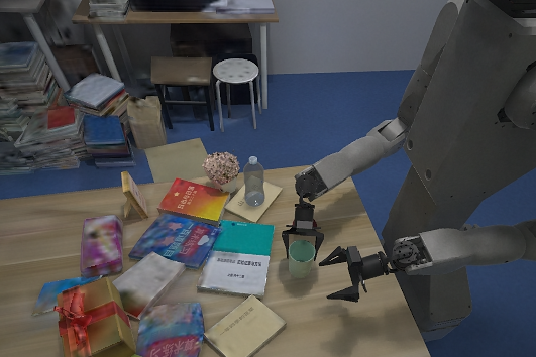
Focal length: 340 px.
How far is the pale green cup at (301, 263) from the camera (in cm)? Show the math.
Physical span ≈ 11.9 cm
Edges: (301, 240), (301, 278)
Apparent span = 278 - 240 = 38 px
Depth = focal length · physical span / apparent span = 340 · 11.9 / 38 = 106.5 cm
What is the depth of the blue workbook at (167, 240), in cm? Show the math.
Physical span ≈ 23.3 cm
Edges: (143, 234), (209, 250)
Apparent span = √((209 - 143)² + (250 - 234)²) = 68 px
Depth = focal length · physical span / apparent span = 340 · 23.3 / 68 = 116.5 cm
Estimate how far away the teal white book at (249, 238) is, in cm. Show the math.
Physical span ≈ 18.4 cm
Edges: (219, 235), (272, 241)
Apparent span = √((272 - 219)² + (241 - 235)²) = 53 px
Depth = focal length · physical span / apparent span = 340 · 18.4 / 53 = 118.0 cm
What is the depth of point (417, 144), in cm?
93.3
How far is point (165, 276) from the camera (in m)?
1.046
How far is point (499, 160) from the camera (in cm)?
86.2
